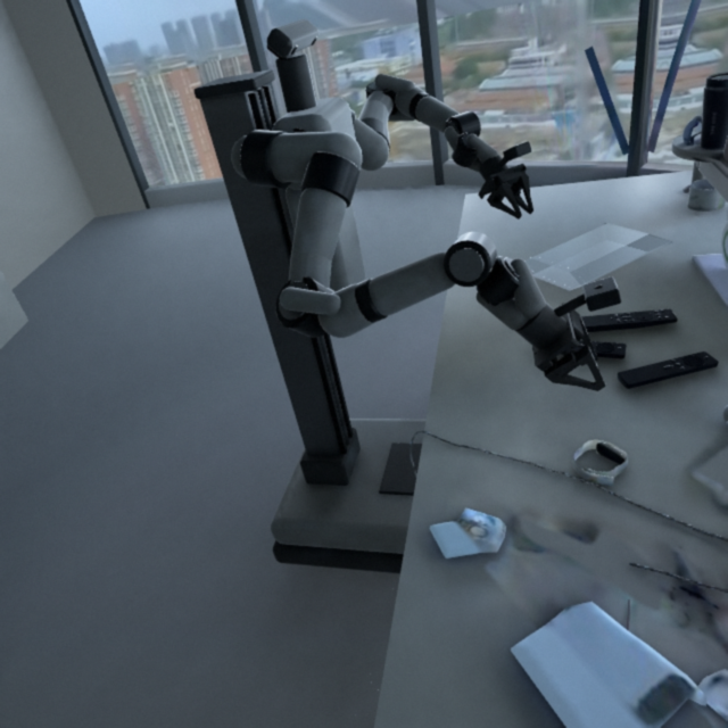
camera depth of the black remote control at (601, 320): 105.7 cm
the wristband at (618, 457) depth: 78.1 cm
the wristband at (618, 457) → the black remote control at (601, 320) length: 35.6 cm
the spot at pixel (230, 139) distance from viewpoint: 113.9 cm
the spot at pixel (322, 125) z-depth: 104.6 cm
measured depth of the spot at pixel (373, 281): 84.5 cm
